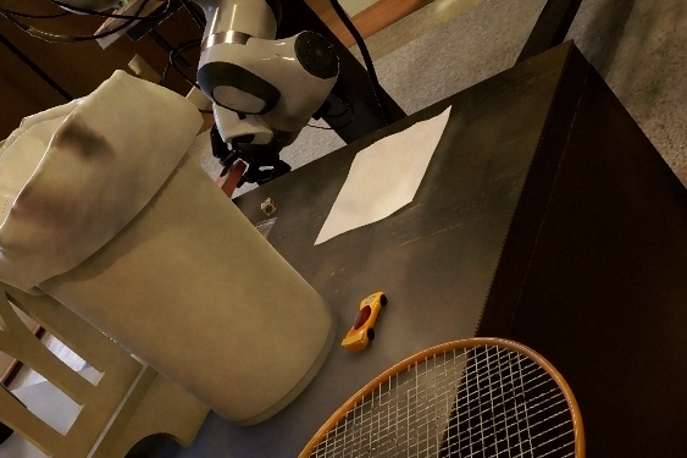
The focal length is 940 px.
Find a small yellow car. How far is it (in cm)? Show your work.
Pixel: (370, 313)
Edges: (352, 351), (381, 291)
Size in pixels = sqrt((381 - 352)**2 + (351 - 291)**2) = 67 px
Actual size ~ 6.7 cm
Distance = focal length * actual size / size in pixels = 940 * 6.7 / 67 = 94.0 cm
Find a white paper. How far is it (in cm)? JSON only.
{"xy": [374, 180], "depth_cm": 113.8}
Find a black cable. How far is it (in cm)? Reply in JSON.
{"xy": [364, 53], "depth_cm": 126.4}
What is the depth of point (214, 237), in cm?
83.4
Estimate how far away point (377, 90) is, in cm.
129.4
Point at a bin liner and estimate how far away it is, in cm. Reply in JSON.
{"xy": [51, 172], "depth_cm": 73.0}
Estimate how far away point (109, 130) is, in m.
0.752
